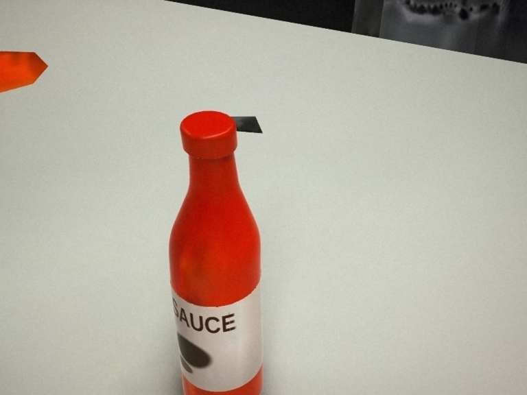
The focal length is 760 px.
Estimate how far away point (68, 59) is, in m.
0.531
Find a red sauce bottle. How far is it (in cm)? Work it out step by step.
Position in the image: (215, 341)
Endpoints: (168, 254), (260, 252)
Span in pixels = sqrt((260 - 168)^2 + (254 - 252)^2) = 92 px
True span ≈ 2.9 cm
Distance = focal length * true span / span in pixels = 760 * 2.9 / 92 = 24.0 cm
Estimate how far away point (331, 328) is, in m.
0.315
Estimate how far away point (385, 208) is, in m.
0.384
